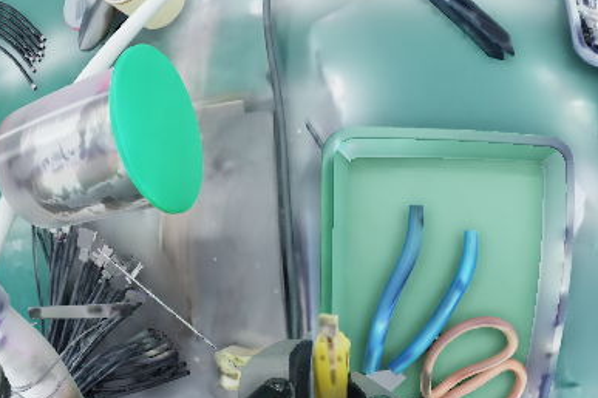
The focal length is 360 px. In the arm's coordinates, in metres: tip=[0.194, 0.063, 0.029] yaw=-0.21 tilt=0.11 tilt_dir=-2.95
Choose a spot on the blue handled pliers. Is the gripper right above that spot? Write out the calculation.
Blue handled pliers: pixel (402, 273)
Spot straight below the gripper: (339, 334)
Error right in the image ~ 0.038 m
Error up in the image ~ 0.041 m
Image right, in the arm's axes = (cos(yaw), sin(yaw)) = (cos(-0.21), sin(-0.21)) = (0.978, -0.208)
Image up, in the arm's axes = (-sin(yaw), cos(yaw)) = (0.208, 0.978)
Move = error right * image right + error up * image up = 0.038 * (0.978, -0.208) + 0.041 * (0.208, 0.978) = (0.046, 0.032) m
Target = tip + move = (0.194, 0.063) + (0.046, 0.032) = (0.240, 0.095) m
Length of the move = sqrt(0.046**2 + 0.032**2) = 0.056 m
Lined up (within 0.02 m)? 0.056 >= 0.02, so no
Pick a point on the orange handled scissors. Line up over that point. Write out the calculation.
Orange handled scissors: pixel (447, 397)
Spot straight below the gripper: (339, 334)
Error right in the image ~ 0.076 m
Error up in the image ~ -0.049 m
Image right, in the arm's axes = (cos(yaw), sin(yaw)) = (cos(-0.21), sin(-0.21)) = (0.978, -0.208)
Image up, in the arm's axes = (-sin(yaw), cos(yaw)) = (0.208, 0.978)
Move = error right * image right + error up * image up = 0.076 * (0.978, -0.208) + (-0.049) * (0.208, 0.978) = (0.064, -0.064) m
Target = tip + move = (0.194, 0.063) + (0.064, -0.064) = (0.258, -0.001) m
Length of the move = sqrt(0.064**2 + (-0.064)**2) = 0.091 m
Already lined up (within 0.02 m)? 0.091 >= 0.02, so no
